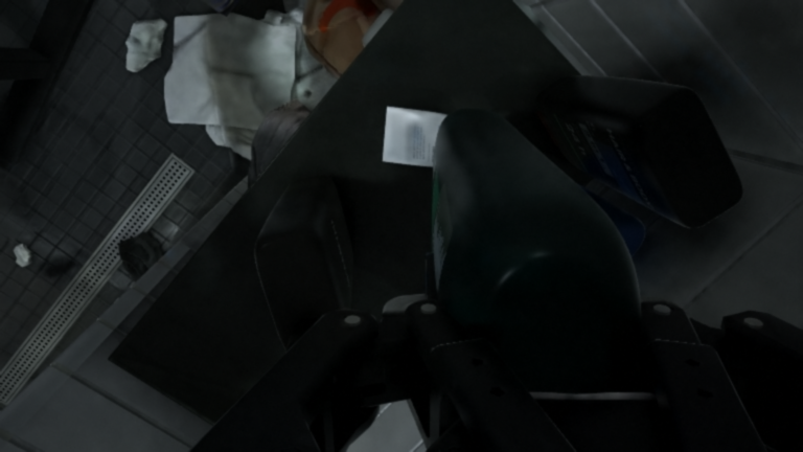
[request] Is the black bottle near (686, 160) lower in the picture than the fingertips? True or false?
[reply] False.
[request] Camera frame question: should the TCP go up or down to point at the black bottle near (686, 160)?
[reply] Up.
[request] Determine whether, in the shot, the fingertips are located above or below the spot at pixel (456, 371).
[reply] Above.
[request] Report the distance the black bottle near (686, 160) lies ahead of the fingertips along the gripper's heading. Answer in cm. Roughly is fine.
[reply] 10 cm.
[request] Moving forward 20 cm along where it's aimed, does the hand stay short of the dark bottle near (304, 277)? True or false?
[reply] False.
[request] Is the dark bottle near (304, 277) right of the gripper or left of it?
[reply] Left.
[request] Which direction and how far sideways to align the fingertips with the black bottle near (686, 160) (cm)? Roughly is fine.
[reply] 10 cm right.
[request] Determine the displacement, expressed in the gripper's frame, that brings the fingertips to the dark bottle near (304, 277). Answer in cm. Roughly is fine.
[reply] 9 cm left; 5 cm down; 10 cm forward.
